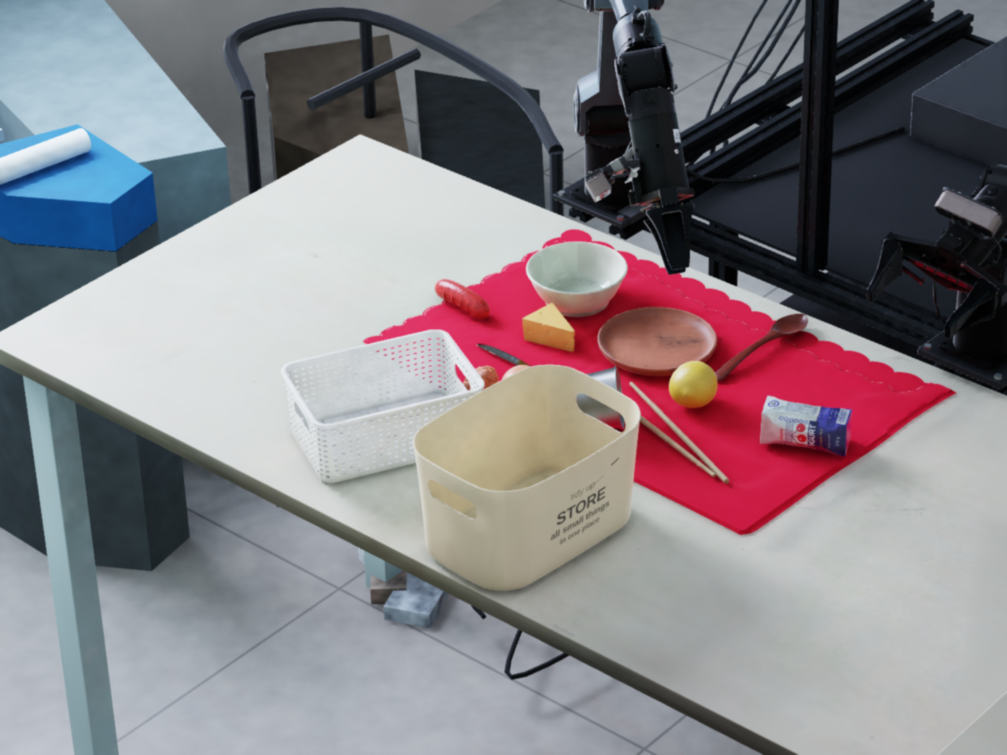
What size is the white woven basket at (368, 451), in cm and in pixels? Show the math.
Actual size ≈ 23.9 cm
Edge pixels: (291, 427), (484, 382)
Size in pixels = √((484 - 291)² + (427 - 382)²) = 198 px
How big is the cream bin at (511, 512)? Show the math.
Actual size ≈ 28.3 cm
Edge pixels: (424, 535), (638, 407)
Size in pixels = √((638 - 424)² + (535 - 407)²) = 249 px
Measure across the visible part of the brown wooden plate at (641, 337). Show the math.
Actual size ≈ 14.8 cm
Edge pixels: (597, 341), (716, 341)
Size in pixels = 716 - 597 = 119 px
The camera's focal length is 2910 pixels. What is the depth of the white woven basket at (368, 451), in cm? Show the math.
Distance from the camera = focal length · actual size / size in pixels = 2910 · 23.9 / 198 = 351.3 cm
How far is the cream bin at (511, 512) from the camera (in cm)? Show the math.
Distance from the camera = focal length · actual size / size in pixels = 2910 · 28.3 / 249 = 330.7 cm
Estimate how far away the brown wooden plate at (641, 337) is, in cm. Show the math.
Distance from the camera = focal length · actual size / size in pixels = 2910 · 14.8 / 119 = 361.9 cm
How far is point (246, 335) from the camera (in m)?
3.705
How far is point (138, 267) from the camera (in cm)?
385.4
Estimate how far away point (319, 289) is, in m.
3.796
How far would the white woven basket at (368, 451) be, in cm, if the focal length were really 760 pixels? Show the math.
Distance from the camera = focal length · actual size / size in pixels = 760 · 23.9 / 198 = 91.7 cm
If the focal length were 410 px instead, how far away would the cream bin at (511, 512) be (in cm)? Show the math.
Distance from the camera = focal length · actual size / size in pixels = 410 · 28.3 / 249 = 46.6 cm
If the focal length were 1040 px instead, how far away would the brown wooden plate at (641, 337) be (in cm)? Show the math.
Distance from the camera = focal length · actual size / size in pixels = 1040 · 14.8 / 119 = 129.3 cm
